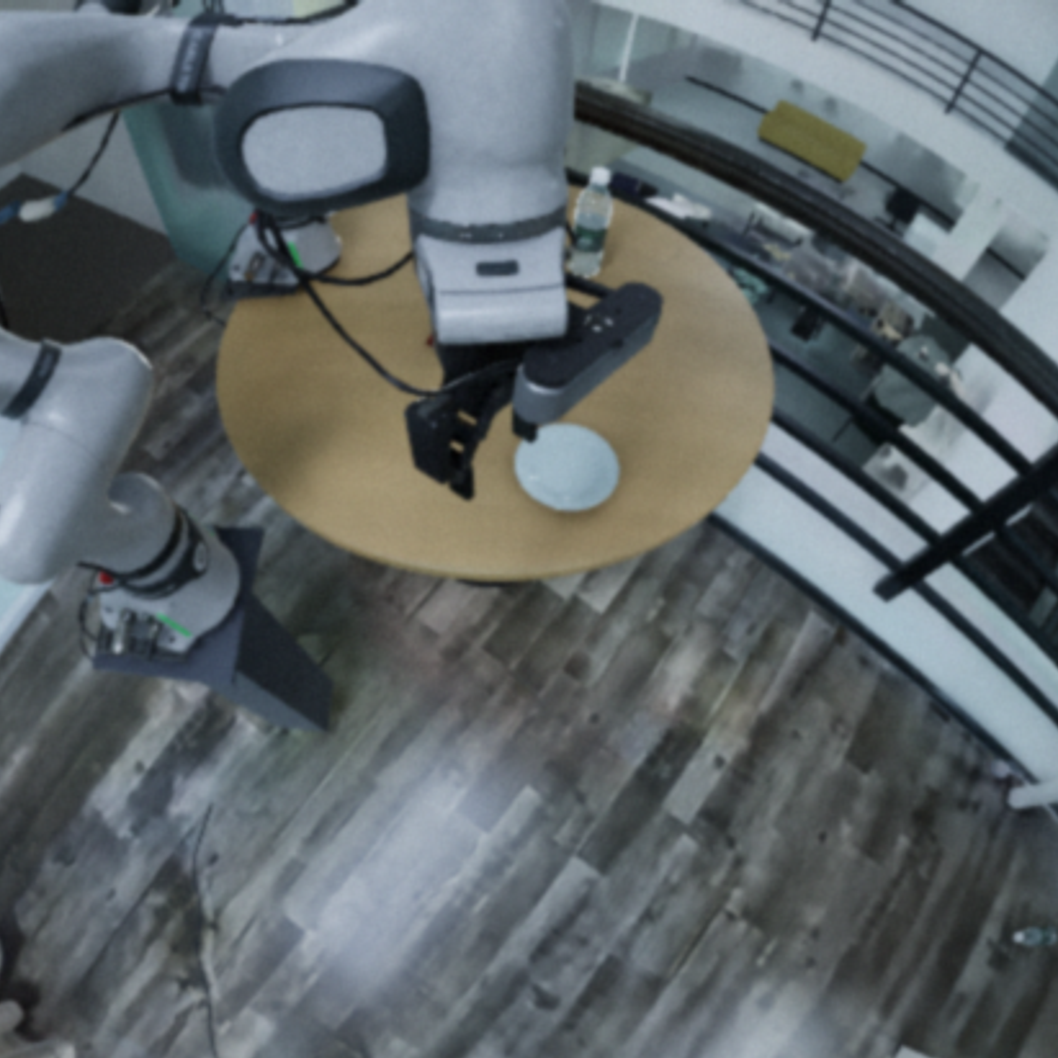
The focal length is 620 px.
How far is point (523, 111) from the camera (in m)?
0.210
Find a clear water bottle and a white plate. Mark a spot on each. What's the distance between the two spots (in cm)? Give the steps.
Clear water bottle: at (588, 220), depth ≈ 92.1 cm
White plate: at (572, 454), depth ≈ 90.9 cm
Difference in the image plane ≈ 44.9 cm
Depth difference = 92.1 - 90.9 = 1.2 cm
Distance = sqrt(difference in the image plane^2 + depth difference^2) = sqrt(44.9^2 + 1.2^2) = 44.9 cm
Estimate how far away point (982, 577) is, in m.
1.308
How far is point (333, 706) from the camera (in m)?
1.523
